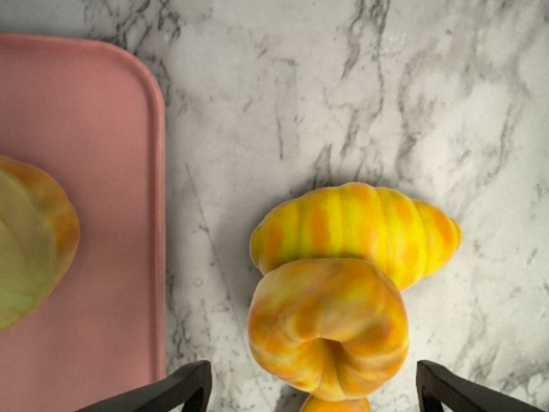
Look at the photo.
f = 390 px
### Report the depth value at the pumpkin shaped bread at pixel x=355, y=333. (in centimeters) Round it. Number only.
19

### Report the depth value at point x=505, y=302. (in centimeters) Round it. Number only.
26

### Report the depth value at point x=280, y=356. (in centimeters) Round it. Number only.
21

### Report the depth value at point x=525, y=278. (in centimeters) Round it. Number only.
25

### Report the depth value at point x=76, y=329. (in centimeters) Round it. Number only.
26

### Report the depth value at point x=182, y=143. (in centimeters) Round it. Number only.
24

